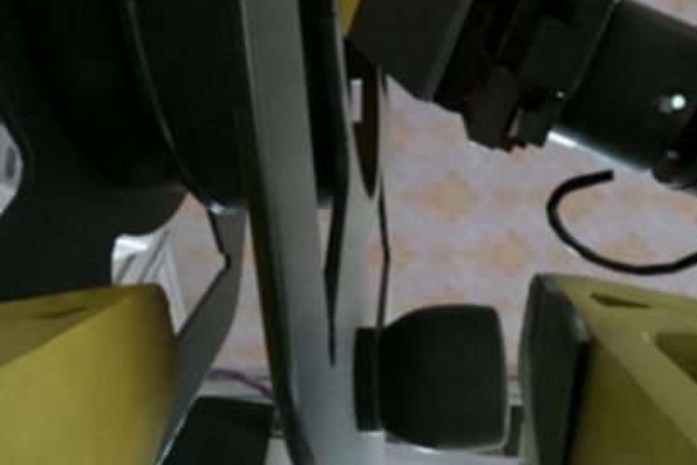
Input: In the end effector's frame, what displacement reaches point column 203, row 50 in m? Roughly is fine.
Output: left 0.03, then up 0.01, then forward 0.06
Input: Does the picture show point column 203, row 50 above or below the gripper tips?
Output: above
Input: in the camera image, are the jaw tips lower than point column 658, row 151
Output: yes
